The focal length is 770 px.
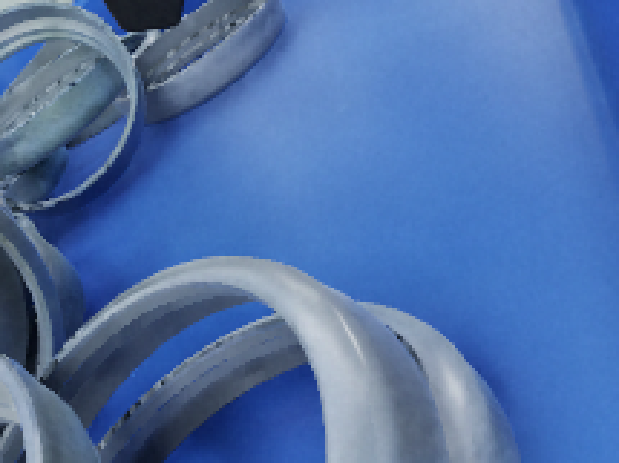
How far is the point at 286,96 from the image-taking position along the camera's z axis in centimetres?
19.7

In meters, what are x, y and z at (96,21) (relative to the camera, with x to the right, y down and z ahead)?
(-0.056, -0.054, 0.220)

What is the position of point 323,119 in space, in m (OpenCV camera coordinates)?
(0.004, -0.023, 0.173)

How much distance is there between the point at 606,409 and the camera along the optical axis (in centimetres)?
7.5

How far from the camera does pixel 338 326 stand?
0.215 ft

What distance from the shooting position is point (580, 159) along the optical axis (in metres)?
0.112

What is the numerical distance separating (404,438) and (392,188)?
0.078 m

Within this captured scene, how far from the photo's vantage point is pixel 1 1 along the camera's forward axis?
1.898ft

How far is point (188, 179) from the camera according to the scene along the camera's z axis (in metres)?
0.190

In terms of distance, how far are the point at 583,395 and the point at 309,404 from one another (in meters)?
0.037

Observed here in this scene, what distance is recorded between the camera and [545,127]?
0.403ft

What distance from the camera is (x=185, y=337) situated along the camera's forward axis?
13.2cm

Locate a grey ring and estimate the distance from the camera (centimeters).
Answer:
(237, 50), 22.2 centimeters
